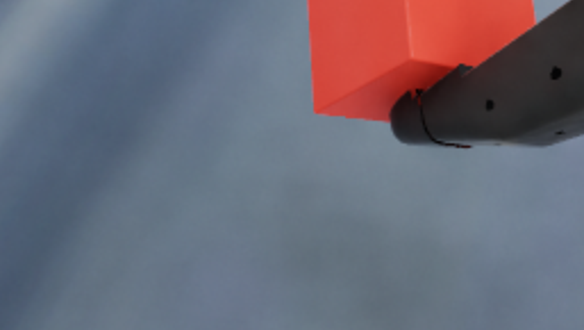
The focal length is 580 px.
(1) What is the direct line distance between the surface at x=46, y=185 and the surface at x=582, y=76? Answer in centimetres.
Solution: about 12.8 centimeters
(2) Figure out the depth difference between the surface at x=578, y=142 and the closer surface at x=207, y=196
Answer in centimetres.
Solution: about 5.2 centimeters
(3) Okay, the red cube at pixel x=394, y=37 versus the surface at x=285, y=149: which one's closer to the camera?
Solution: the red cube at pixel x=394, y=37
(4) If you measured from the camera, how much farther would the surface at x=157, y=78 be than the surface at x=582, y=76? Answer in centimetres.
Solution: about 10.0 centimeters
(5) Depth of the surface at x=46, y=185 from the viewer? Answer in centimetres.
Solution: about 15.1 centimeters
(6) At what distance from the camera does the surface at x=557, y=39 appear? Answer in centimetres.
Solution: about 7.0 centimeters
